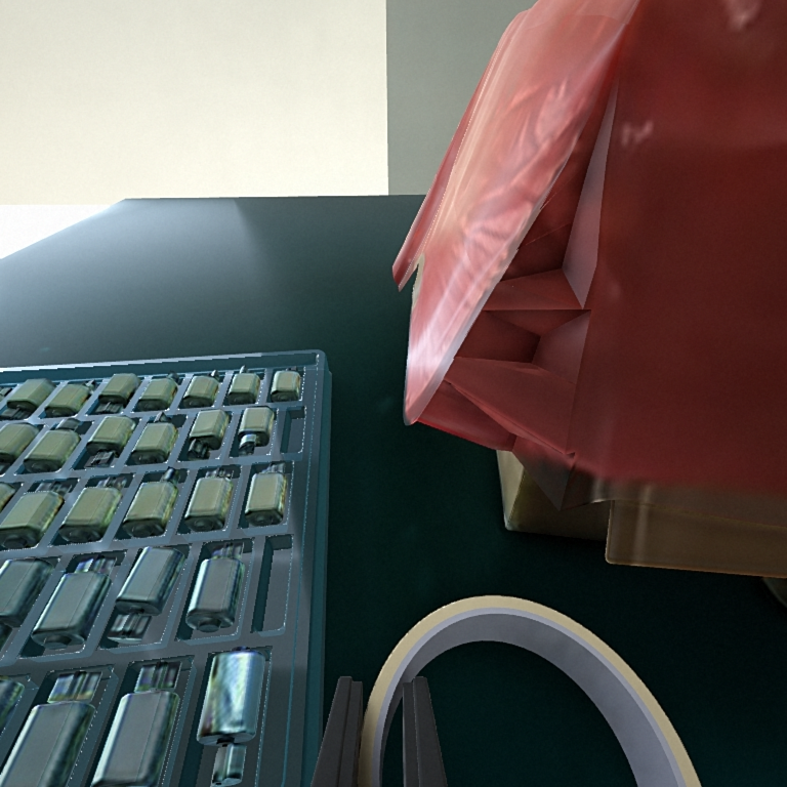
Q: Identify the one nearer the gripper fingertips: the silver-grey motor at (x=64, y=722) or the greenish-beige motor at (x=113, y=402). Tell me briefly.
A: the silver-grey motor
